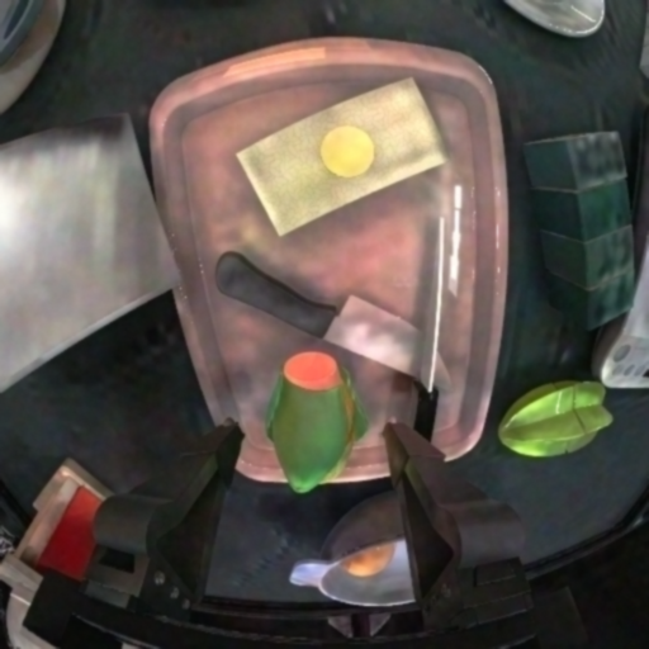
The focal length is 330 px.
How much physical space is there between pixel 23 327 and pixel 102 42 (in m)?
0.146

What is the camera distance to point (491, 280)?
139 millimetres

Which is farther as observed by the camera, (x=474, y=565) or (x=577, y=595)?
(x=577, y=595)

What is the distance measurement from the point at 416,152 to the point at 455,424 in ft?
0.493

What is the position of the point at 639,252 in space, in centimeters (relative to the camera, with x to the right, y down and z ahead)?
(16.5, -3.8, 11.5)

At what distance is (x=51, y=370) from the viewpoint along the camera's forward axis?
167mm

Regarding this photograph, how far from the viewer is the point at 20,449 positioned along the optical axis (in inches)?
7.92

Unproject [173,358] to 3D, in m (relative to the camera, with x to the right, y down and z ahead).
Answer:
(-0.081, 0.018, 0.164)

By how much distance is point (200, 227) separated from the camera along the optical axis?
5.34 inches

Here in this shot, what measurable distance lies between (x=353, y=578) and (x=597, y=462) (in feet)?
0.811

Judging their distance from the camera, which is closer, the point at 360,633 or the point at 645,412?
the point at 645,412

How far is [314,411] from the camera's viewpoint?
129 millimetres

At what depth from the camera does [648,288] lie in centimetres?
11.7

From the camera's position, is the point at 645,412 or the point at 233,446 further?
the point at 645,412

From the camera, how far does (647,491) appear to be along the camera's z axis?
10.39 inches

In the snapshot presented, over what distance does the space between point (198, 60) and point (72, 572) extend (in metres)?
0.316

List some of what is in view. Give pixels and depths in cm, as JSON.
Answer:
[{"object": "green ribbed toy", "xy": [582, 394], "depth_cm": 15.1}, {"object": "rectangular block", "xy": [314, 155], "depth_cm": 10.4}, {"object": "dark green block", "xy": [593, 203], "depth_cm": 9.9}, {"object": "knife", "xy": [377, 342], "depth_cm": 15.1}]

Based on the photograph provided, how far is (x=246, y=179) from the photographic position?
0.421 ft
